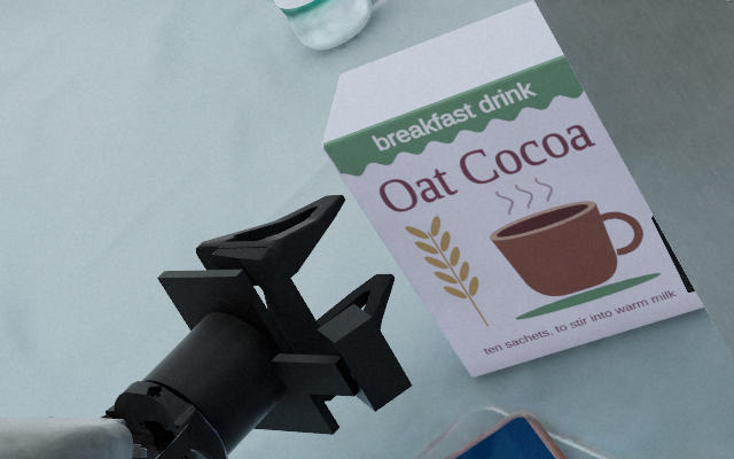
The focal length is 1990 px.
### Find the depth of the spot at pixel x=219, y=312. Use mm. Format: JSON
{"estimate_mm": 1005}

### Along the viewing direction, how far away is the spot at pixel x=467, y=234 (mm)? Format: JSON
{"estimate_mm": 1033}

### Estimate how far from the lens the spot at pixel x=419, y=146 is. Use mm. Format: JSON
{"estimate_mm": 1002}

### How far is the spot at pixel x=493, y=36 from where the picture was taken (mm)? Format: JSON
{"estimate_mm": 1008}

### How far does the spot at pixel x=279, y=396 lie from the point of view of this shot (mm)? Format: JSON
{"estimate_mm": 1005}

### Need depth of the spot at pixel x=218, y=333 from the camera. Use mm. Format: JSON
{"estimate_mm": 992}

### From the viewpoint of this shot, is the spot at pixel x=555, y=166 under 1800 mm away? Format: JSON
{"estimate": true}

